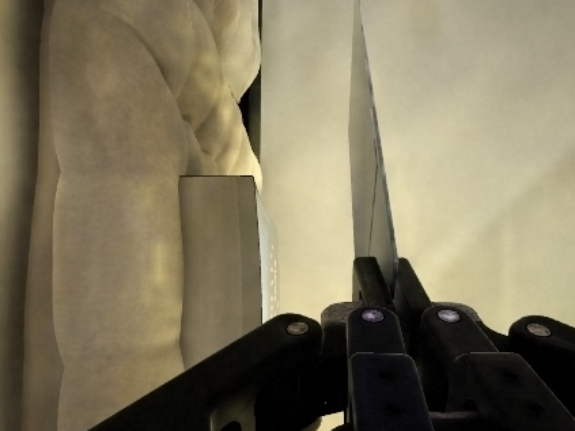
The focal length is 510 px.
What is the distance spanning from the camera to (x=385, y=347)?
110mm

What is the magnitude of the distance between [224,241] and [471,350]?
165 millimetres

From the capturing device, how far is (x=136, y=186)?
0.23 meters

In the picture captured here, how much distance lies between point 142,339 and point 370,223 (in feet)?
0.35

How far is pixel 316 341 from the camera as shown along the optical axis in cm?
11.1

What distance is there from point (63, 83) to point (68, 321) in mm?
100

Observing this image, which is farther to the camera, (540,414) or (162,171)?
(162,171)

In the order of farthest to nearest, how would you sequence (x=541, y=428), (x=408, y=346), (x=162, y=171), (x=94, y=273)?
1. (x=162, y=171)
2. (x=94, y=273)
3. (x=408, y=346)
4. (x=541, y=428)

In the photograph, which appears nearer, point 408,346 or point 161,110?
point 408,346

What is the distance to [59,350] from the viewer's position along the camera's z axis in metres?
0.20

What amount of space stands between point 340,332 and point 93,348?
12.5 cm

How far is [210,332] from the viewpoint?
24.7cm

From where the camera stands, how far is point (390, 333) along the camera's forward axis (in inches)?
4.52

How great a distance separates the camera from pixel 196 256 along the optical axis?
0.828 feet

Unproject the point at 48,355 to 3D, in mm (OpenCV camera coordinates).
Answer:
(-96, 56, 205)

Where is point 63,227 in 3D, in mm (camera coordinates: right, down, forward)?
(-92, 5, 212)

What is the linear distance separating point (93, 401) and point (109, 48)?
0.15 meters

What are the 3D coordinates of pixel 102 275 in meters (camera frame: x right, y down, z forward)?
(-0.077, 0.025, 0.214)

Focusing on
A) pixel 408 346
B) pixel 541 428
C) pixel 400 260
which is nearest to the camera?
pixel 541 428

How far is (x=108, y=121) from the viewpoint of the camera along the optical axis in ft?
0.75

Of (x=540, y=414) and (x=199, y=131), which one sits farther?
(x=199, y=131)

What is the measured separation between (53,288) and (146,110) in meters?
0.09

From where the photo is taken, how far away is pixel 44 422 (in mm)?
202
